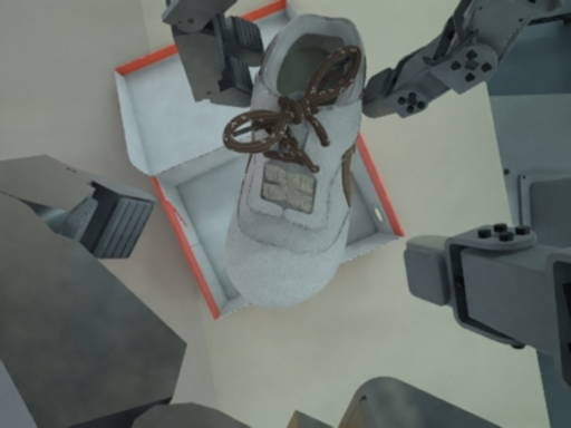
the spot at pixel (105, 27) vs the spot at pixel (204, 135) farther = The spot at pixel (105, 27).
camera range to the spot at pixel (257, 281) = 21.9 cm.
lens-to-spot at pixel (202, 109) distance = 40.5 cm.
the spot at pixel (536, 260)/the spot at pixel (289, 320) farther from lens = The spot at pixel (289, 320).
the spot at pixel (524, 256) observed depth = 10.5 cm.
